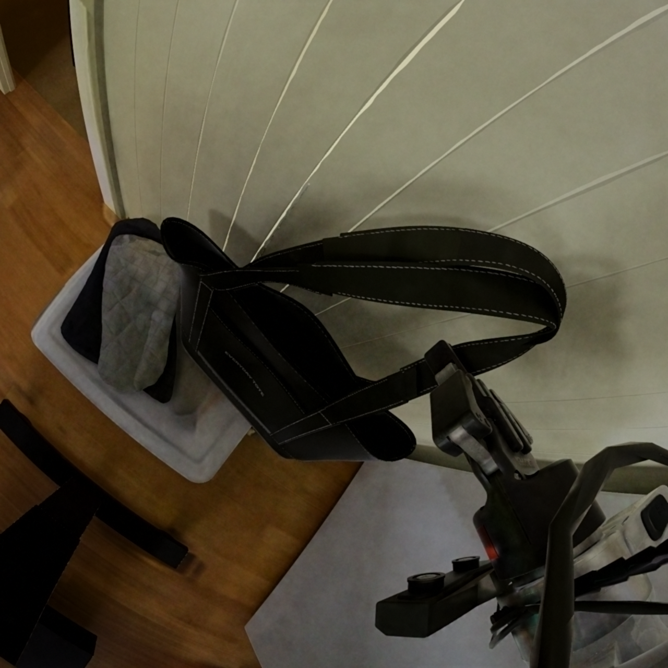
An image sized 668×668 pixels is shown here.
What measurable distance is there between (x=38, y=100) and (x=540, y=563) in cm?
166.2

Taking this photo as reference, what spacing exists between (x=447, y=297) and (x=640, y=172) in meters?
0.178

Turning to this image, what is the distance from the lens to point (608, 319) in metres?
0.260

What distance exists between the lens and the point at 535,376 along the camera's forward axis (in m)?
0.394

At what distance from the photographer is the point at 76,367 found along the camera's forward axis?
24.41 inches

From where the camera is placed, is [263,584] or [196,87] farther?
[263,584]

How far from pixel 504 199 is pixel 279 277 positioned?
0.206 m

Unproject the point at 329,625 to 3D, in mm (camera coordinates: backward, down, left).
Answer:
(-585, 668, 11)

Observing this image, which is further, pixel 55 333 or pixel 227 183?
pixel 55 333

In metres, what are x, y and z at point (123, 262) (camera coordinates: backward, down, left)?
(-0.601, -0.147, 0.432)

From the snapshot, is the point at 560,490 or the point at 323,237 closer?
the point at 560,490

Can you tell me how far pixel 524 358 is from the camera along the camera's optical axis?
38.5 centimetres

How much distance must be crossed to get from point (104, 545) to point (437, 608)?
979 mm

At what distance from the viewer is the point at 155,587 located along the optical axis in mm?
705

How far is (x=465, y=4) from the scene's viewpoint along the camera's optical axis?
0.138 m

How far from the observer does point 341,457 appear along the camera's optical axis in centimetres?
53.3

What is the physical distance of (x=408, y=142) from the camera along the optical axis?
259 mm

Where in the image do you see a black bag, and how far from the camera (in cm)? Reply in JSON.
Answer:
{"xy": [305, 418], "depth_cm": 48.2}
